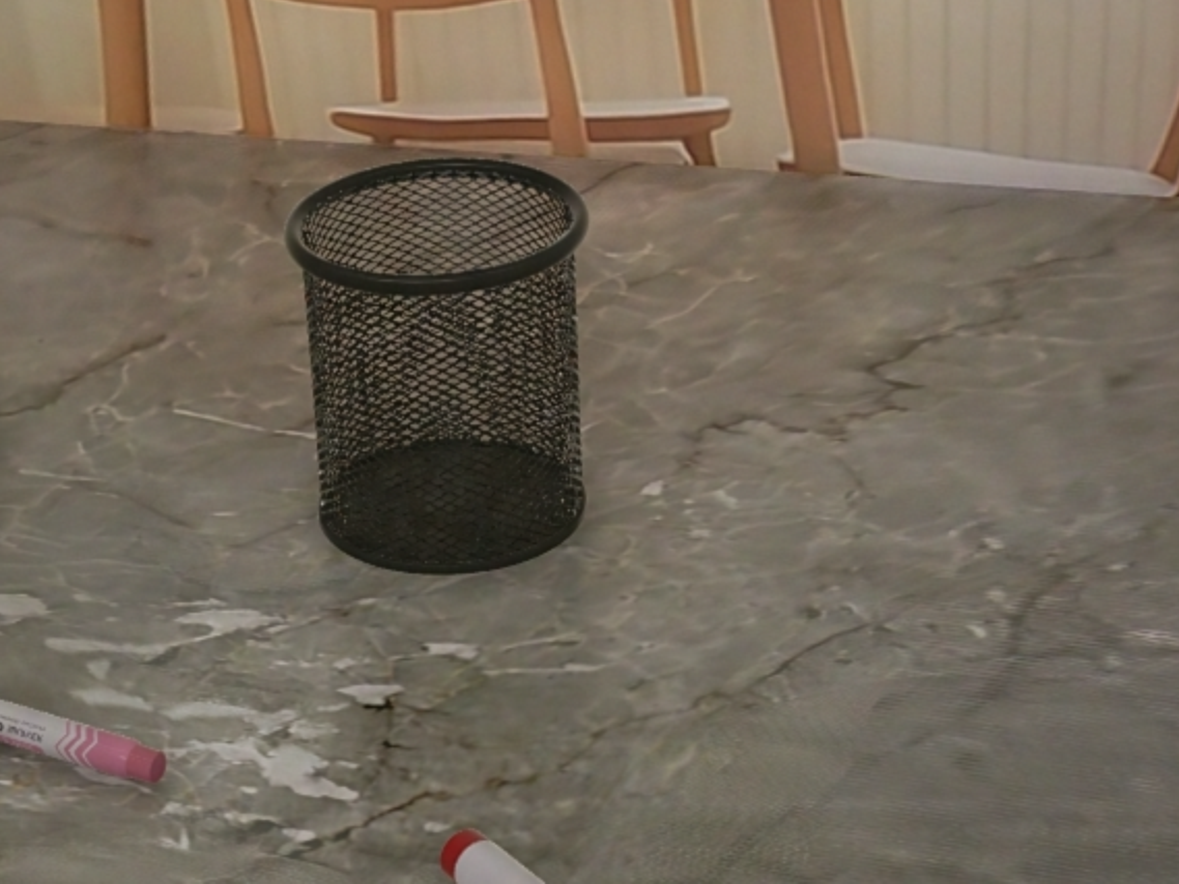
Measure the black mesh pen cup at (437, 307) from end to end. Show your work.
Actual span ≈ 12.8 cm
Endpoints: (437, 157), (437, 575)
Span in pixels = 575 - 157 = 418 px
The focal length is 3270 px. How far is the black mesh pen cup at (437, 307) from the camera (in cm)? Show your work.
Distance = focal length · actual span / span in pixels = 3270 · 12.8 / 418 = 100.1 cm
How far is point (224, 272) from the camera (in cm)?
117.0
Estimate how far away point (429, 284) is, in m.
0.916
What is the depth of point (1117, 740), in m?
0.863
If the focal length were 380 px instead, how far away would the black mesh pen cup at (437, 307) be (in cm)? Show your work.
Distance = focal length · actual span / span in pixels = 380 · 12.8 / 418 = 11.6 cm
